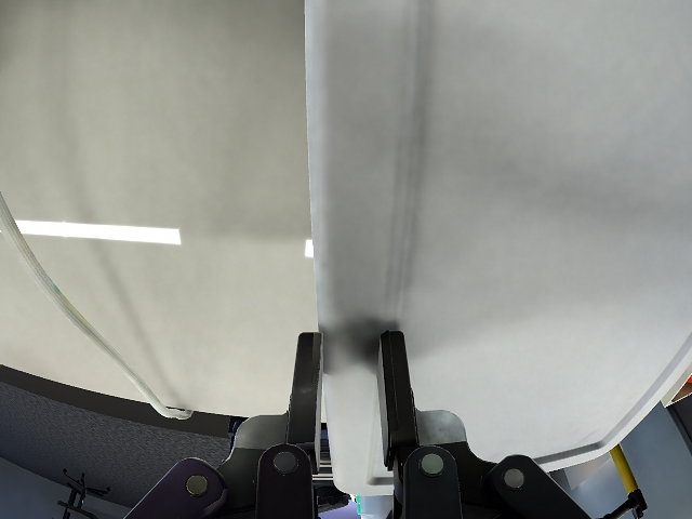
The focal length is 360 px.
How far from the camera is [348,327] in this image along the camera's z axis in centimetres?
10.0

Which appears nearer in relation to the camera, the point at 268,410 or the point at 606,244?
the point at 606,244

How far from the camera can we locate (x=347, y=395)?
12.0 cm

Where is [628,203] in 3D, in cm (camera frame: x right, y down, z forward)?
(8.3, -1.6, 8.2)

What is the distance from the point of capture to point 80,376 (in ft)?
1.177

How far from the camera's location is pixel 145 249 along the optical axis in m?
0.253

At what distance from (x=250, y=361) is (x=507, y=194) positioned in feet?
1.006

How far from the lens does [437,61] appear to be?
0.064 m

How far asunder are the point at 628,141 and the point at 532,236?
0.129 feet

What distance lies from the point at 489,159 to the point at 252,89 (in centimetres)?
16.6

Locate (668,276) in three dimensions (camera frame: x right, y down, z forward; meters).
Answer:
(0.124, 0.006, 0.098)

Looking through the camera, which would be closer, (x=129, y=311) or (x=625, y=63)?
(x=625, y=63)

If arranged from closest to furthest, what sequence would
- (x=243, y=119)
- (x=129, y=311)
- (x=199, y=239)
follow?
1. (x=243, y=119)
2. (x=199, y=239)
3. (x=129, y=311)

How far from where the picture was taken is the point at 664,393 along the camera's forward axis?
0.144 metres

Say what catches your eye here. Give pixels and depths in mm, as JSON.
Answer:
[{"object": "white power cable", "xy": [29, 264], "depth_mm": 154}]

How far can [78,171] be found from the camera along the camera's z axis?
21.1 cm

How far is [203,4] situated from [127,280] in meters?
0.227

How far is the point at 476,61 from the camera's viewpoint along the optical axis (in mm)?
63
